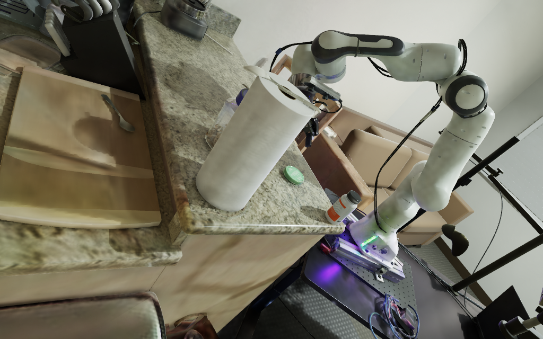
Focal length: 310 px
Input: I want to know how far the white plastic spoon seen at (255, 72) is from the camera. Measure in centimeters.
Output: 55.8 cm.
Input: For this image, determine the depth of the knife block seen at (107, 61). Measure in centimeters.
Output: 87.0 cm.
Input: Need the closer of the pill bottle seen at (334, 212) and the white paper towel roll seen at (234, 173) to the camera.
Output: The white paper towel roll.
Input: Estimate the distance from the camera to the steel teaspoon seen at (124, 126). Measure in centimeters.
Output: 83.1 cm.
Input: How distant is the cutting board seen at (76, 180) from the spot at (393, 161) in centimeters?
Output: 226.0 cm.
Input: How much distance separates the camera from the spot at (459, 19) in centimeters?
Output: 211.6 cm.
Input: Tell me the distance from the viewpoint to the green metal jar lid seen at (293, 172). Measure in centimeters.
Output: 93.0 cm.
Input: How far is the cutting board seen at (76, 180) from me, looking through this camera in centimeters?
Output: 63.9 cm.
